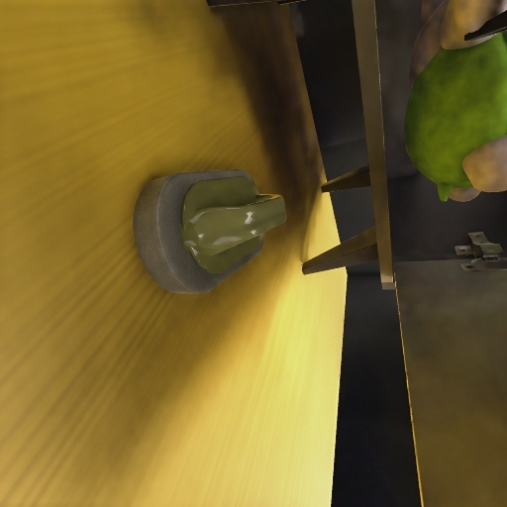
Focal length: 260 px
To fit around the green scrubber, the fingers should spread 0.086 m.
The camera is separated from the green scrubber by 0.144 m.
